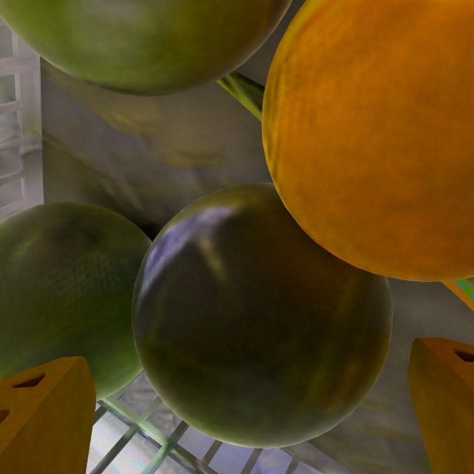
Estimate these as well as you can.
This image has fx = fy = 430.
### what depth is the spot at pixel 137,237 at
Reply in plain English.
The z-distance from the camera to the spot at pixel 137,237 is 12.8 cm.

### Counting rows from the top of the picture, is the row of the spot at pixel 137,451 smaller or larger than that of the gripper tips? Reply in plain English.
The row number is larger for the spot at pixel 137,451.

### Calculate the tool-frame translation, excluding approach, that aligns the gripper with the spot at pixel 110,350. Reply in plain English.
Aligning the claw with the spot at pixel 110,350 in the gripper's own frame takes 3.6 cm left and 1.1 cm down.

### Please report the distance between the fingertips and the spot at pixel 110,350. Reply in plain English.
Right now, the spot at pixel 110,350 is 4.0 cm from the gripper tips.

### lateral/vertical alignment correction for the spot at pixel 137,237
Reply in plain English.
The alignment correction needed for the spot at pixel 137,237 in the gripper's own frame is 3.2 cm left and 0.6 cm up.

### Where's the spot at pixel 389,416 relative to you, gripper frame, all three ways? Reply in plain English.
Using the gripper's own axes, the move from the fingertips to the spot at pixel 389,416 is 4.5 cm right, 4.5 cm down and 1.8 cm forward.

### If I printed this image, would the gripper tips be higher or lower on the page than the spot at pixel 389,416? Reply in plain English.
In the image, the gripper tips appear higher than the spot at pixel 389,416.

